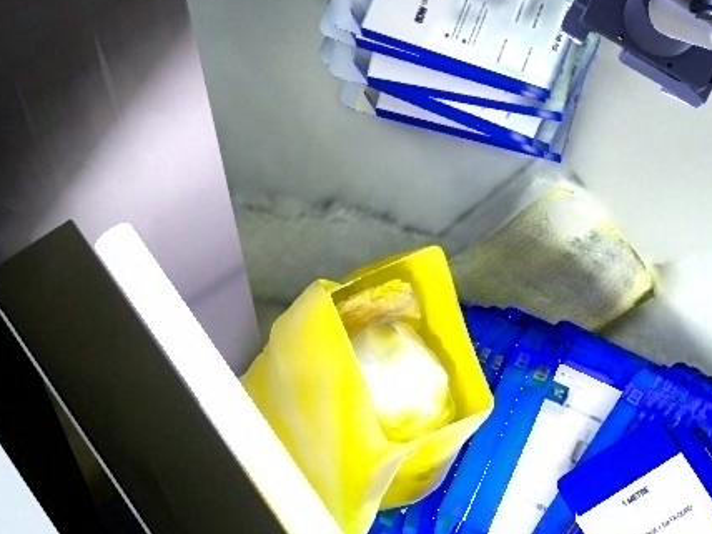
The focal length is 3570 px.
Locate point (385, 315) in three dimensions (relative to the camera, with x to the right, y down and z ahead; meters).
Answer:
(0.021, 0.034, 2.552)

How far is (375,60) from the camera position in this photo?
273.1 centimetres

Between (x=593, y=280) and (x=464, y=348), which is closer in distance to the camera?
(x=464, y=348)

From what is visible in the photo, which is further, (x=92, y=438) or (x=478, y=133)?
(x=478, y=133)

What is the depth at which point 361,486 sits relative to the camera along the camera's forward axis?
253.6cm

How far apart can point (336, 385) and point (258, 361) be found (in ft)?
0.759

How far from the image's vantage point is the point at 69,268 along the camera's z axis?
2.167 m

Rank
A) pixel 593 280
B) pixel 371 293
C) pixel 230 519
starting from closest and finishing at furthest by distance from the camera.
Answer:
pixel 230 519 < pixel 371 293 < pixel 593 280

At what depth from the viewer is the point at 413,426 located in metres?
2.529

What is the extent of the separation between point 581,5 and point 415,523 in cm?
41.0

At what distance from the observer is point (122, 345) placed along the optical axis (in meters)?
2.150

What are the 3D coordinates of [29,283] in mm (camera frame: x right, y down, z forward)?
(-198, 10, 2165)

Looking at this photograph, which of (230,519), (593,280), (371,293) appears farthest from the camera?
(593,280)

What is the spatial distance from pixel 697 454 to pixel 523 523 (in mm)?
141

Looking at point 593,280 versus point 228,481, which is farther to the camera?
point 593,280

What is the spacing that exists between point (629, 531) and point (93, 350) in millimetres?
625

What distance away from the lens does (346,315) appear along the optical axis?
2.542 meters

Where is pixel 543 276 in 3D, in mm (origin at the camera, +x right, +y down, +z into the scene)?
(146, 8, 2792)

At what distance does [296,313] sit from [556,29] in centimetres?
32.4

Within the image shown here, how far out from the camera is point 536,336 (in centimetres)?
271.9

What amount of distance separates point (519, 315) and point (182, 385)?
2.113 ft

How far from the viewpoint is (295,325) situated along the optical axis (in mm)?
2544

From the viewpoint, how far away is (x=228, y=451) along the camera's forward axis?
6.974ft
